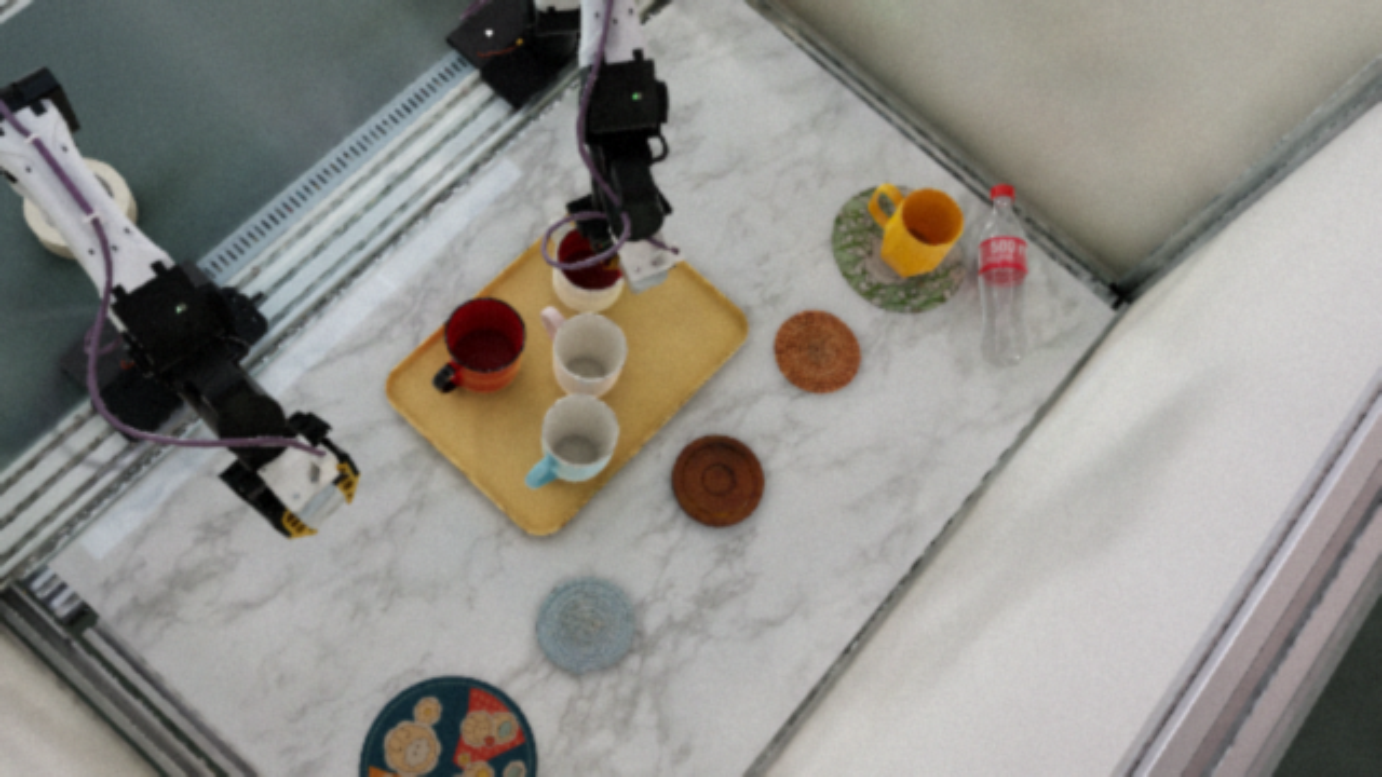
Q: Planning a pinch grasp: is the yellow cup at pixel (920, 223) narrower than the 0.04 m finger gap? Answer yes or no.
A: no
Q: What gripper opening do I need for the light blue cup at pixel (592, 441)? Give it in meters. Number only.
A: 0.08
Q: How wide do my fingers need to spread to hold the brown woven round coaster at pixel (806, 352)? Give it in meters. Number only.
A: 0.11
Q: How wide does the hand have to open to take the grey blue round coaster at pixel (594, 609)? Give it in meters. Number only.
A: 0.11
